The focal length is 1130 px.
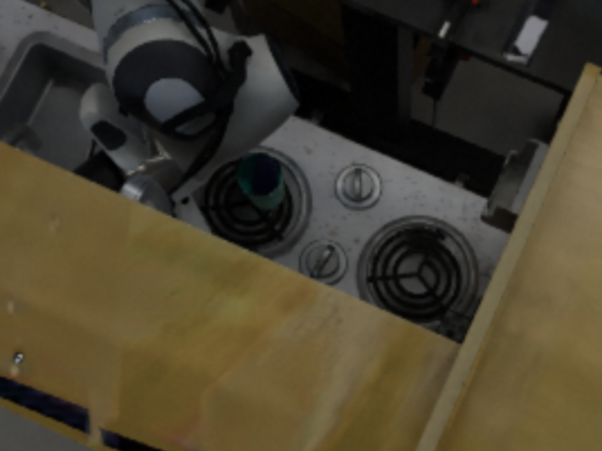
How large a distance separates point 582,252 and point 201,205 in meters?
0.576

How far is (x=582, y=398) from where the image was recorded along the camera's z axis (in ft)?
2.518

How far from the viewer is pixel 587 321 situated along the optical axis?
780 mm

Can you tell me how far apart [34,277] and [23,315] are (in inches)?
1.13

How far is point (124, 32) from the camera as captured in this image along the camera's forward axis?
0.975 metres

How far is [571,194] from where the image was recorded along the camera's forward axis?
0.803 metres

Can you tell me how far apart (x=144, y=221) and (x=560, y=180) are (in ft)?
0.998

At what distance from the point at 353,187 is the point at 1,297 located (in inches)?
20.17

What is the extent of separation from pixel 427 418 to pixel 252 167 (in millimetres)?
501

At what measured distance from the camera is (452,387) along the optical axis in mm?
758

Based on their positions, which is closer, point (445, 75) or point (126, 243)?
point (126, 243)

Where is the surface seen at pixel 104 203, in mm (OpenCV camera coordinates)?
(-143, -16, 850)

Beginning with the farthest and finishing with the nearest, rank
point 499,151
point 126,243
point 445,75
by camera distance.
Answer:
point 499,151 > point 445,75 > point 126,243

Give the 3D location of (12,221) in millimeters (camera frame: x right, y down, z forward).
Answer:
(-210, -3, 853)

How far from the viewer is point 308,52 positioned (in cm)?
189.4

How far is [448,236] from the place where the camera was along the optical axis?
1244 mm

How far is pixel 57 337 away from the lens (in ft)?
2.720

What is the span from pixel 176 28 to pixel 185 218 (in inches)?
9.19

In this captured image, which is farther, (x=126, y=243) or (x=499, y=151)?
(x=499, y=151)

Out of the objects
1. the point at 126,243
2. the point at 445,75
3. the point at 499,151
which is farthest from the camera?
the point at 499,151

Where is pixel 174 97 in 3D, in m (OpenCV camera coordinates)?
(-0.106, -0.108, 0.974)

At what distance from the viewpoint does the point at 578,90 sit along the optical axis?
0.802 meters
